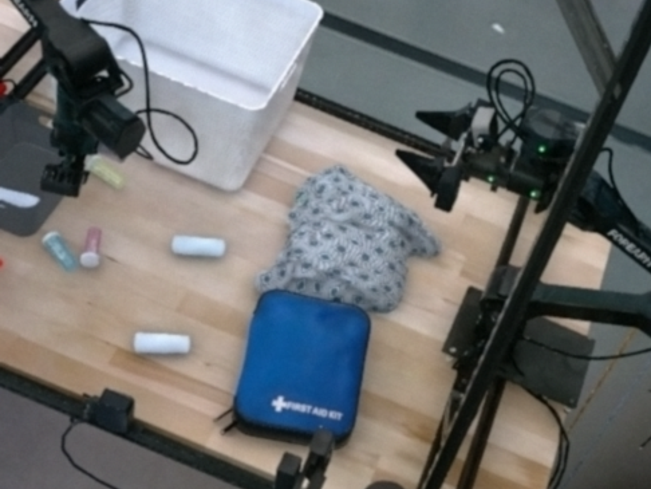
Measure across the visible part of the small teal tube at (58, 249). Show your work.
Physical size ≈ 6.1 cm
Edges: (49, 237), (73, 269)
Apparent size = sqrt((73 - 49)^2 + (269 - 237)^2) = 40 px
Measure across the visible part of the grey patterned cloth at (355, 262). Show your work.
Physical size ≈ 22.1 cm
Edges: (289, 220), (404, 294)
Apparent size = sqrt((404 - 289)^2 + (294 - 220)^2) = 137 px
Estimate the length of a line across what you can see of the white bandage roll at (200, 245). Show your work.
Physical size ≈ 8.2 cm
Edges: (171, 244), (224, 247)
Apparent size = sqrt((224 - 171)^2 + (247 - 244)^2) = 53 px
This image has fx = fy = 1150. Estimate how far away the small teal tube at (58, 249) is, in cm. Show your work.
Distance = focal length * physical size / apparent size = 1150 * 6.1 / 40 = 175.4 cm
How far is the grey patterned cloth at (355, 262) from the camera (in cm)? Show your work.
Distance = focal length * physical size / apparent size = 1150 * 22.1 / 137 = 185.5 cm
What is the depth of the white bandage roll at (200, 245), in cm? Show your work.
Distance = focal length * physical size / apparent size = 1150 * 8.2 / 53 = 177.9 cm
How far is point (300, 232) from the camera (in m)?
1.801
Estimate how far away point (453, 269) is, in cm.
191.1
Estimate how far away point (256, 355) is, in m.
1.640
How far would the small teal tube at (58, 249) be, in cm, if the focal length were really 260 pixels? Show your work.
Distance = focal length * physical size / apparent size = 260 * 6.1 / 40 = 39.6 cm
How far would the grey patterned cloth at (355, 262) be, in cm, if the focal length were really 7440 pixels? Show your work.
Distance = focal length * physical size / apparent size = 7440 * 22.1 / 137 = 1200.2 cm
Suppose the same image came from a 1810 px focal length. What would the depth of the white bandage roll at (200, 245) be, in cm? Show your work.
Distance = focal length * physical size / apparent size = 1810 * 8.2 / 53 = 280.0 cm
